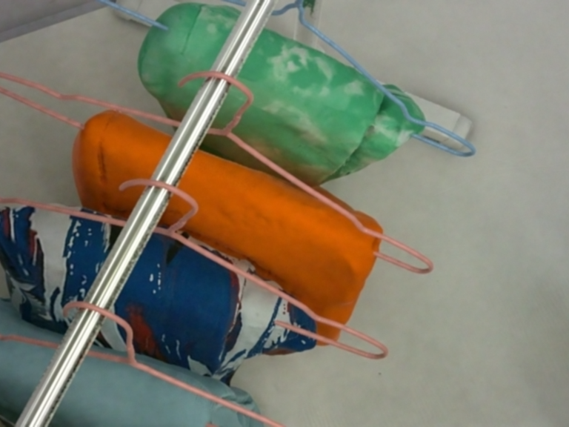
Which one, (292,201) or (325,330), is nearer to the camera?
(292,201)

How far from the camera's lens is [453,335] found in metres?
1.63

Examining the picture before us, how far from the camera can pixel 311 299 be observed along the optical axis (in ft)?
4.81

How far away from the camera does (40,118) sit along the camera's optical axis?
166.3 centimetres

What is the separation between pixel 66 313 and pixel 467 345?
562 mm

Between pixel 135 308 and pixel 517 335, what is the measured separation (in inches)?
17.18

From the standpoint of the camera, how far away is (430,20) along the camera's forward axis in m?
1.74

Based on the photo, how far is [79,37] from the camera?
1695 mm

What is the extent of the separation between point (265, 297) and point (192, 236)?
0.09 meters

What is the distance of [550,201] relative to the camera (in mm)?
1682

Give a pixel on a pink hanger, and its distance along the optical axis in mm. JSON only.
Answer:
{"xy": [238, 270], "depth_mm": 1293}

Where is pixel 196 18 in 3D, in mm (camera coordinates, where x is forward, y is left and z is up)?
(1399, 73, 161)

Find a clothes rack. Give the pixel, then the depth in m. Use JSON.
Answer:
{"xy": [50, 395], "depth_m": 1.125}

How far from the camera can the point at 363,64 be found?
1713 millimetres

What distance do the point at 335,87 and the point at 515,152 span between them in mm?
345

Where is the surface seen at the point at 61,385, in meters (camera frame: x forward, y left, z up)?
(1.128, 0.149, -0.115)

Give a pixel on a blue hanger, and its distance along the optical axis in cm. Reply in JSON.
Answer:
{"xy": [298, 3], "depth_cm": 127.9}

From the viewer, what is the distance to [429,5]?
1741 millimetres

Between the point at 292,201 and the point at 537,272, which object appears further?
the point at 537,272

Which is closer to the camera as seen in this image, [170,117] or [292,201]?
[292,201]
